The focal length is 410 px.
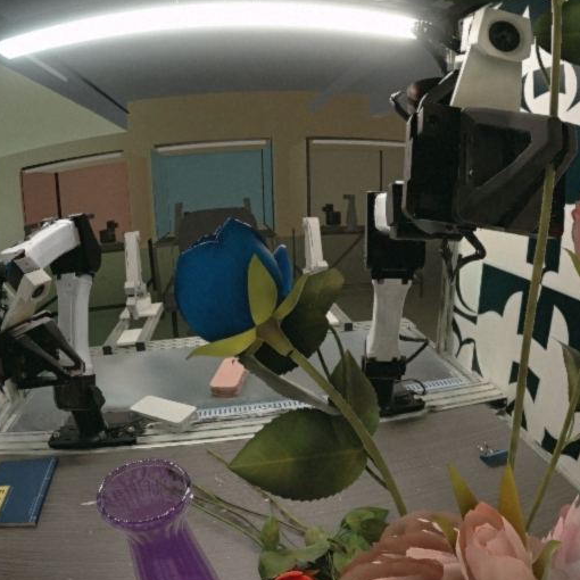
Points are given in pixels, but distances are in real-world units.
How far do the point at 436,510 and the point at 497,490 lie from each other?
121 millimetres

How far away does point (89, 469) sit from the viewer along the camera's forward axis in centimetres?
66.0

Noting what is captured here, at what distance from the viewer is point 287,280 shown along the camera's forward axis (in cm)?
19.4

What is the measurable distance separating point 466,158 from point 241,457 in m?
0.188

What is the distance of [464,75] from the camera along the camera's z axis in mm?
216

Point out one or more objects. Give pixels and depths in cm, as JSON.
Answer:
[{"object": "blue flower", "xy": [230, 304], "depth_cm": 16.7}, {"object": "dark blue book", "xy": [25, 487], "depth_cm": 58.0}]

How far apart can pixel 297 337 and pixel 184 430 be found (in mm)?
680

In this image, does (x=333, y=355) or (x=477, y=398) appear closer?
(x=477, y=398)

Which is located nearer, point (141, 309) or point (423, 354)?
point (423, 354)

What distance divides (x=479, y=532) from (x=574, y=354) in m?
0.241

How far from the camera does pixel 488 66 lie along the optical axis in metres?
0.210

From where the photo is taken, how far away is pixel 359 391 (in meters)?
0.200

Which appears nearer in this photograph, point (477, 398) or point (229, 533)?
point (229, 533)

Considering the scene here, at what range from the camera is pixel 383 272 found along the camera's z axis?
2.146ft

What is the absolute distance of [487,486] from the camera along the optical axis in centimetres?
57.4

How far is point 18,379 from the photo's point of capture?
410 mm

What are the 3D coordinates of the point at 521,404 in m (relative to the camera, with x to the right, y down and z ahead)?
(0.111, 0.053, 0.171)

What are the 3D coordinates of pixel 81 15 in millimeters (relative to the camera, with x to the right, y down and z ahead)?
(-500, -669, 754)
